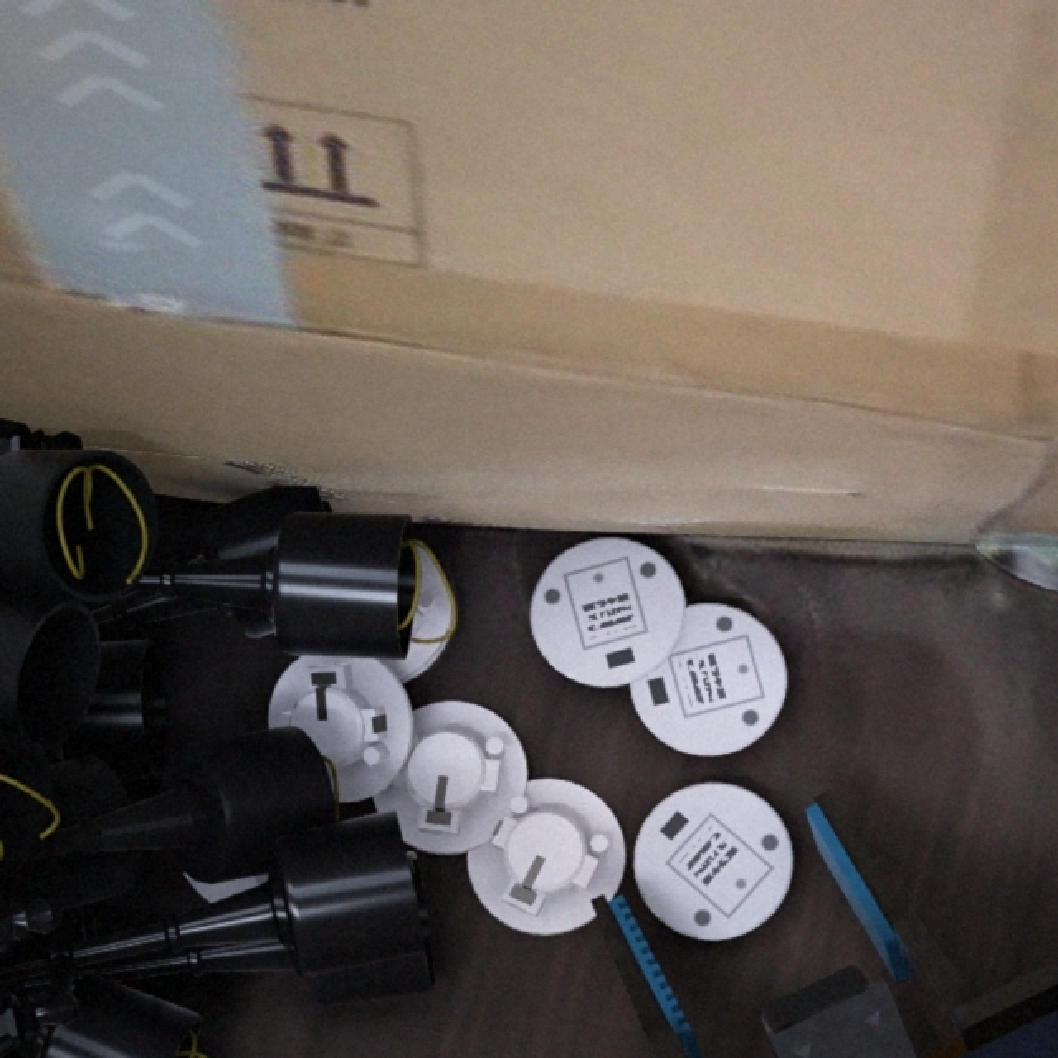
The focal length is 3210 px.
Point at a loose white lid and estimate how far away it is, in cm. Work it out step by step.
Pixel: (549, 827)
Edges: (501, 922), (602, 801)
Size in pixels = √((602 − 501)² + (922 − 801)²) = 158 px
Actual size ≈ 3.9 cm
Distance from the camera = focal length × actual size ÷ size in pixels = 3210 × 3.9 ÷ 158 = 79.2 cm
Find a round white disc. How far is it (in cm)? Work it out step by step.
Pixel: (708, 843)
Edges: (634, 860), (793, 860)
Size in pixels = 793 − 634 = 159 px
Actual size ≈ 3.9 cm
Distance from the camera = focal length × actual size ÷ size in pixels = 3210 × 3.9 ÷ 159 = 78.7 cm
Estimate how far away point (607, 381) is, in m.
0.649
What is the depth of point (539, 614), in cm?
80.3
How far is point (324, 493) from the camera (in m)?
0.777
